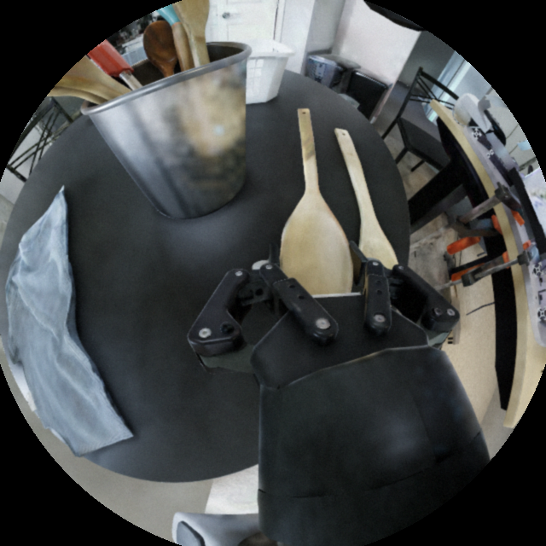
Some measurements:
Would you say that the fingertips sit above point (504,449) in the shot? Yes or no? Yes.
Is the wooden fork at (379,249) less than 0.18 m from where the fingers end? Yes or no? Yes.
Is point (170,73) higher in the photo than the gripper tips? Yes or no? Yes.
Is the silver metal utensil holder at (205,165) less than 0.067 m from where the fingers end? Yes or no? No.
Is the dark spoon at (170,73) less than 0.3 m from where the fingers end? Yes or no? Yes.
